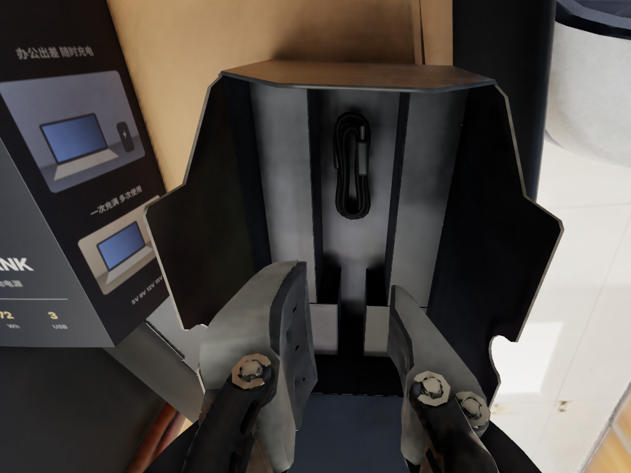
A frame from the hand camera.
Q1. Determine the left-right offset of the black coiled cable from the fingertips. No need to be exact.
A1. Left 1 cm

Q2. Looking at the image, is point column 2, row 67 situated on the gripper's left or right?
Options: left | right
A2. left

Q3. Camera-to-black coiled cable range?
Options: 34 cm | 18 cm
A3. 18 cm

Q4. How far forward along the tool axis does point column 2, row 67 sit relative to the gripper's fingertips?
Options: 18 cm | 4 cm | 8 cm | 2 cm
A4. 4 cm

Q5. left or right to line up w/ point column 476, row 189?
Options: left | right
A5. right

